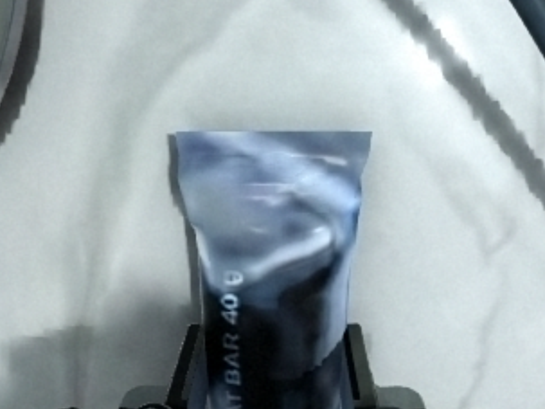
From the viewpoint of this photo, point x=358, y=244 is 152 millimeters away.
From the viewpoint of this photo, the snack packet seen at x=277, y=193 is 118 millimeters away.
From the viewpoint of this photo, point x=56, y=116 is 146 millimeters away.
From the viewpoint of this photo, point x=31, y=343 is 170 millimeters away.
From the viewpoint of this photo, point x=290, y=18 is 135 millimeters away.
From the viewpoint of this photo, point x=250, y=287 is 126 millimeters away.
